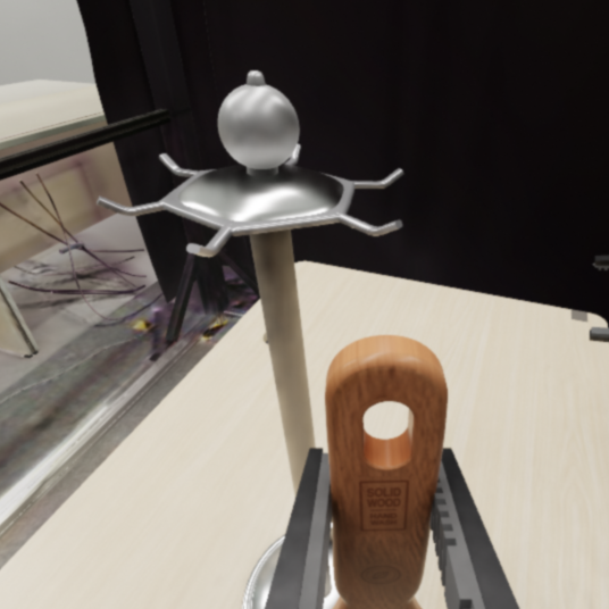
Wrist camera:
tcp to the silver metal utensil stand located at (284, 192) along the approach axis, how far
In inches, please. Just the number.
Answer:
3.1
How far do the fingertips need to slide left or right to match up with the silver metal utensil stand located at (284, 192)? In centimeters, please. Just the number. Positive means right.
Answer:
-3.6
